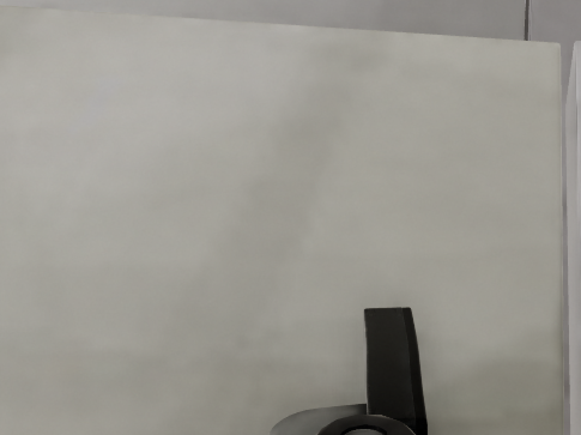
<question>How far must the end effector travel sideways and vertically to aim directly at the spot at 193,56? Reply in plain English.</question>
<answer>The horizontal and vertical correction to target the spot at 193,56 is 7.1 cm to the left and 2.8 cm up.</answer>
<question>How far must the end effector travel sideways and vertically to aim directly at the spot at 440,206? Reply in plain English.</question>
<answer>The horizontal and vertical correction to target the spot at 440,206 is 1.8 cm to the left and 0.8 cm up.</answer>
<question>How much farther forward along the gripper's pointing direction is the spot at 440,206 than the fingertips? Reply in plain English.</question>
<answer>The forward distance from the fingertips along the gripper's pointing direction to the spot at 440,206 is 4.8 cm.</answer>
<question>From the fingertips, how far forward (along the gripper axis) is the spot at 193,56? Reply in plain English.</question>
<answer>The approach depth from the fingertips to the spot at 193,56 is about 10.1 cm.</answer>
